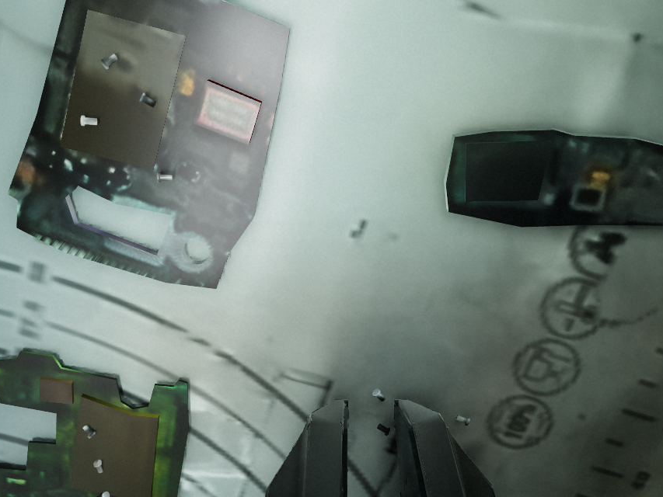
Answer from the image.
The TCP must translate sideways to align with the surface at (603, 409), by 0.064 meters to the right.
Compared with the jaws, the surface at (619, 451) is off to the right.
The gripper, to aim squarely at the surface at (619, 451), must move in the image down.
